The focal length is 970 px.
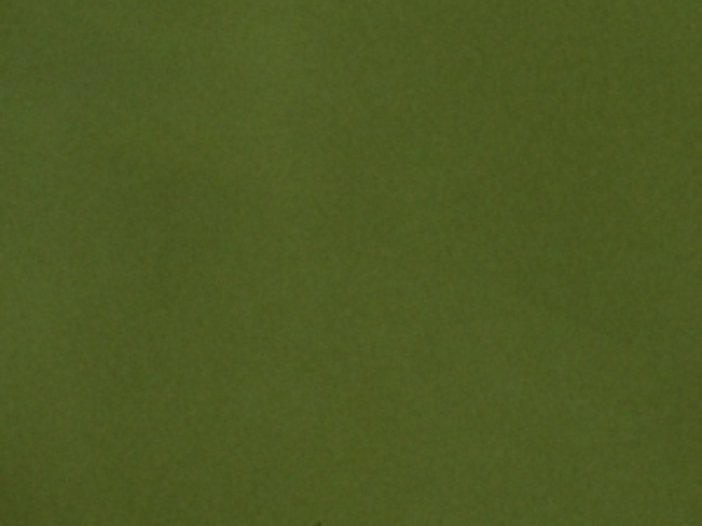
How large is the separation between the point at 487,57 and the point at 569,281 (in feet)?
0.172

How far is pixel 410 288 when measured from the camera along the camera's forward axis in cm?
21.1

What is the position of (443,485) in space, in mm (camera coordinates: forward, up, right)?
(198, -45, 18)

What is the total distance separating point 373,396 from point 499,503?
0.116ft

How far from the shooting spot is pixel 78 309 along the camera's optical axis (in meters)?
0.266

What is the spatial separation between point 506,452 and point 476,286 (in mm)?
34

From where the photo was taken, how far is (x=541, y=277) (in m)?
0.196

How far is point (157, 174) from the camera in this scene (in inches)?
10.17

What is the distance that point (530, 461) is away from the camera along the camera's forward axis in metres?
0.190

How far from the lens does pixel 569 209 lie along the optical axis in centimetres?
19.5

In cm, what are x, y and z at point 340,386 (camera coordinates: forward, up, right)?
(21.5, -2.8, -0.3)

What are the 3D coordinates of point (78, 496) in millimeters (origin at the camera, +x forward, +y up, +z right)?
(253, -63, -73)

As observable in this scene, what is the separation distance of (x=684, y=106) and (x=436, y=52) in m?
0.055

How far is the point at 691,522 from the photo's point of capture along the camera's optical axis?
17.3 centimetres

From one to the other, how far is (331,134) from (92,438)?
0.340 ft

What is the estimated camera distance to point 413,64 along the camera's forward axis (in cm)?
22.1

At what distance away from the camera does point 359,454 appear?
210 mm

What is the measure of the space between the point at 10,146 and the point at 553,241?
0.180 meters
